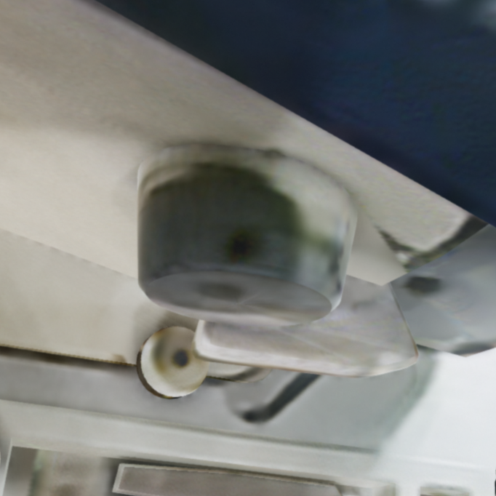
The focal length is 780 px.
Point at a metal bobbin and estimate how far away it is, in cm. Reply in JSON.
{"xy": [169, 379], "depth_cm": 26.1}
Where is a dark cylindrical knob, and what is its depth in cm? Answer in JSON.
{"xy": [233, 238], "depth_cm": 16.4}
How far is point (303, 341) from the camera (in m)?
0.213
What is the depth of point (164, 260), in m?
0.170
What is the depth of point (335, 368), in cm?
21.3
